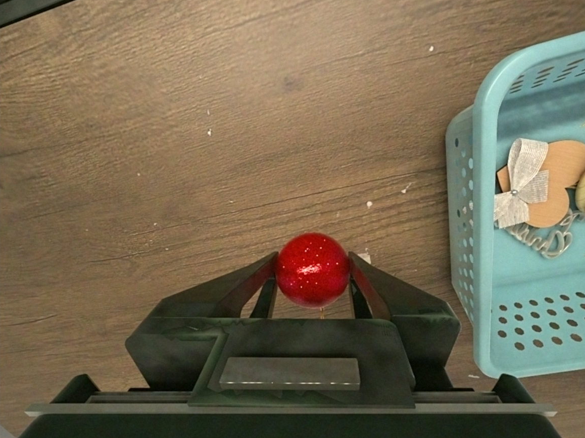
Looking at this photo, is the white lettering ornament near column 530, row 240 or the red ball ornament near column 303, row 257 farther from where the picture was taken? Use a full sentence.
For the white lettering ornament near column 530, row 240 versus the red ball ornament near column 303, row 257, the deeper object is the white lettering ornament.
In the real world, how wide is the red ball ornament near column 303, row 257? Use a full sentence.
The width across the red ball ornament near column 303, row 257 works out to 4.1 cm.
